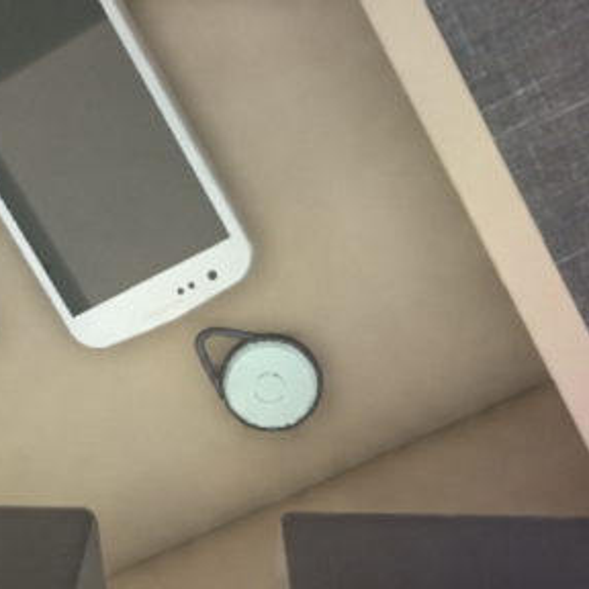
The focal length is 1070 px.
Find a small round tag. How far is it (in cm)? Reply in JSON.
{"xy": [268, 395], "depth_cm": 34.5}
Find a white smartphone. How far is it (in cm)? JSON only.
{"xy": [127, 258], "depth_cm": 33.6}
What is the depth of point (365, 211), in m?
0.33
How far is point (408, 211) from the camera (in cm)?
32.9
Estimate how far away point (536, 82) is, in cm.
78.4
